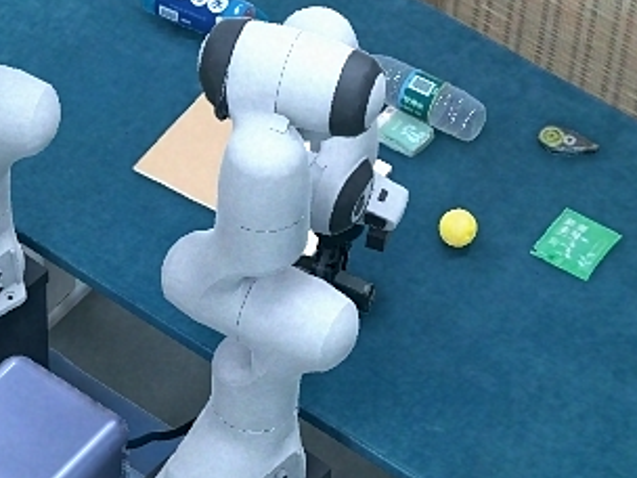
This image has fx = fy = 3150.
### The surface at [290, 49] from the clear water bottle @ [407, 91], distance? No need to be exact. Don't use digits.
three feet

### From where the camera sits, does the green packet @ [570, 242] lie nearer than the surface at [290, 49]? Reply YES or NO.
NO

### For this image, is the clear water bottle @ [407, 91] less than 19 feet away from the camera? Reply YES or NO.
YES

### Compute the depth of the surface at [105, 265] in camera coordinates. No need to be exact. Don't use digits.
fourteen feet

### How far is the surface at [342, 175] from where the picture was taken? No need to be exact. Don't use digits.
thirteen feet

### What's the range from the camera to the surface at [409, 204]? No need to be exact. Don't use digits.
fourteen feet

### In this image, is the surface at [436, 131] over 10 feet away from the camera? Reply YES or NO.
YES

